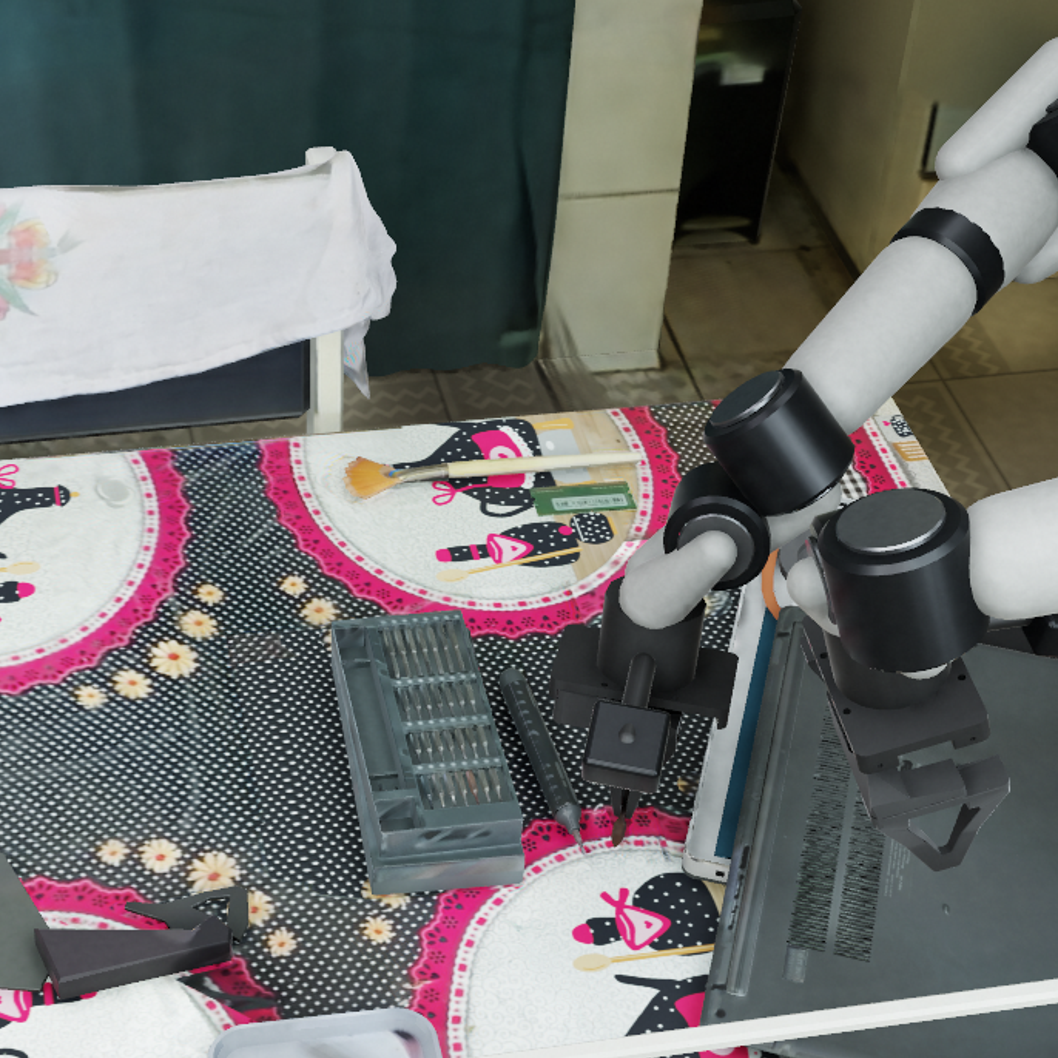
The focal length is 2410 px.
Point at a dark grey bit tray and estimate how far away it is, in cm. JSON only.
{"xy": [431, 721], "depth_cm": 143.0}
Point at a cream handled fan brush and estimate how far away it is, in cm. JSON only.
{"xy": [369, 481], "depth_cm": 166.6}
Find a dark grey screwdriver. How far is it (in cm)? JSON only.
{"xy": [551, 773], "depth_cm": 143.7}
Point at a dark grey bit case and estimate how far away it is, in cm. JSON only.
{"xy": [505, 858], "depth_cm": 137.5}
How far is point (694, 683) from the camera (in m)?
1.36
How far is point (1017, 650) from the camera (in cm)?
153.3
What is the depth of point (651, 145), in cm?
289.5
